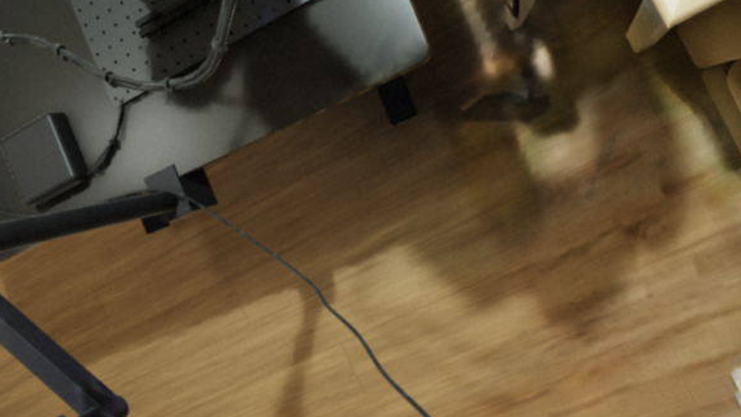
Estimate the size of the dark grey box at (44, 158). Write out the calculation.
Physical span ~ 12.2 cm
Endpoints: (30, 123), (59, 193)
Apparent span = sqrt((59 - 30)**2 + (193 - 123)**2) = 76 px
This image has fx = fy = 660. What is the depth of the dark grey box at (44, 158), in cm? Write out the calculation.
Distance = focal length * physical span / apparent span = 660 * 12.2 / 76 = 105.9 cm
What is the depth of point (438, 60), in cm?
167.6
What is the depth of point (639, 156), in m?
1.546
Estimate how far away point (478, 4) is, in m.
1.634
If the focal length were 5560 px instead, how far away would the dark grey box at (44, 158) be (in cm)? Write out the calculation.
Distance = focal length * physical span / apparent span = 5560 * 12.2 / 76 = 892.5 cm
